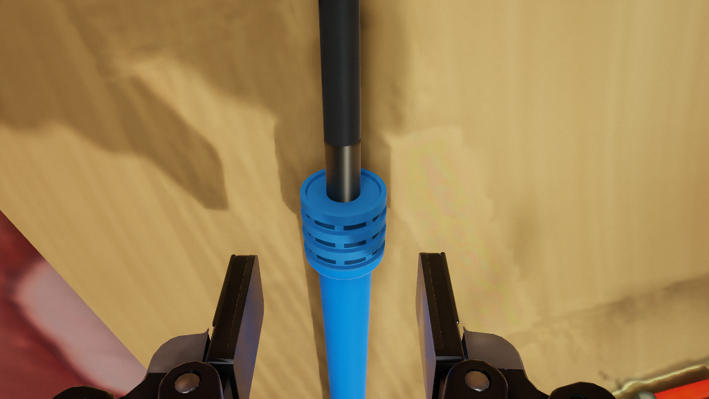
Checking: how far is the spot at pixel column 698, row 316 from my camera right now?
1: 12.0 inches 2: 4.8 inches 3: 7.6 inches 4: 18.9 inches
3
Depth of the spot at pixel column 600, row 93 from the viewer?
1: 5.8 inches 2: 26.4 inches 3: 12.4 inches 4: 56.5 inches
1
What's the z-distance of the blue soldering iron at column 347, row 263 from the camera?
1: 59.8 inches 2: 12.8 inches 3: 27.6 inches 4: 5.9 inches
4
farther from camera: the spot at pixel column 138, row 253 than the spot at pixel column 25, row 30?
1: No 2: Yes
2
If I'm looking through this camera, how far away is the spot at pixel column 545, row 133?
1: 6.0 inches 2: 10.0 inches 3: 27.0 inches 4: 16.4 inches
1
